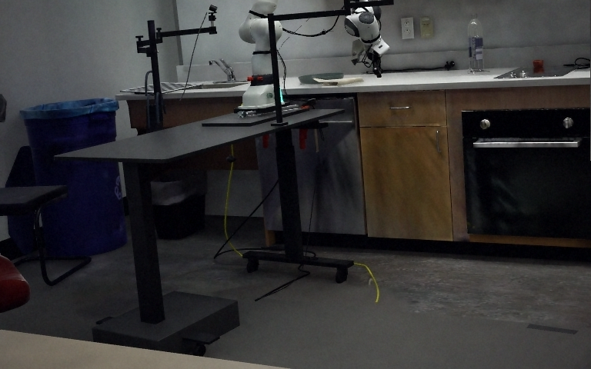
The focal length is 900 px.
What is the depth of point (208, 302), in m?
3.710
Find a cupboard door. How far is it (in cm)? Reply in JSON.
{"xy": [399, 200], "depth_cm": 444.7}
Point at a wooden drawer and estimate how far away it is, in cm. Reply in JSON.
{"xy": [411, 113], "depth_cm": 431.8}
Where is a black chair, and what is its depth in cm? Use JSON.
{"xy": [18, 196], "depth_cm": 451.5}
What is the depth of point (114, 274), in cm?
464.9
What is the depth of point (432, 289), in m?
3.962
